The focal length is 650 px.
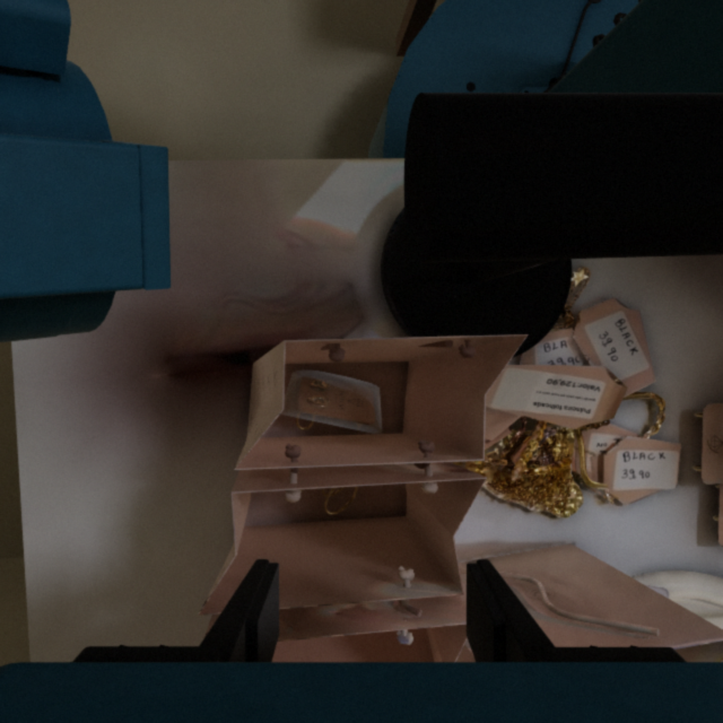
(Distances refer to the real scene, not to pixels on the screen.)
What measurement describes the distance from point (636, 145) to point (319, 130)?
3.496 ft

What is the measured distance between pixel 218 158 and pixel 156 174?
3.462ft

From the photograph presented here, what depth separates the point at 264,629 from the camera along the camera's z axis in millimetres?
168

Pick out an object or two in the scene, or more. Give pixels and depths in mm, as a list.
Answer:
- pink paper gift bag (426,392): 342 mm
- earring pack (357,406): 361 mm

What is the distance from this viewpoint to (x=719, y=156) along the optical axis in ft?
0.50

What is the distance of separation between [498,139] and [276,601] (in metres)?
0.14

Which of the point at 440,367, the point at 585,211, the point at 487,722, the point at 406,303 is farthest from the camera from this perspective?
the point at 406,303

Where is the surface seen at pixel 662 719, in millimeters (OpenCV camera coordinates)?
(45, 53, 96)

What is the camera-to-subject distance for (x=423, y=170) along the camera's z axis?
16.1 cm

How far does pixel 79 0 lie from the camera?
1.09 metres

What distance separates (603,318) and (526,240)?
0.27m

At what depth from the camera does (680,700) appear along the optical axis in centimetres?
10.0

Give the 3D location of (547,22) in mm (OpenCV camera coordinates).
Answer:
(256, -468, 892)

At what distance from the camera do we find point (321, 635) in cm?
25.2

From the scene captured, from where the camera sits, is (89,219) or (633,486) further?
(633,486)

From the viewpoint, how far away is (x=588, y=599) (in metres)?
0.33

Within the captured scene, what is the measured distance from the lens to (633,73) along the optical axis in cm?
62.8

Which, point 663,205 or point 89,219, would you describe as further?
point 663,205
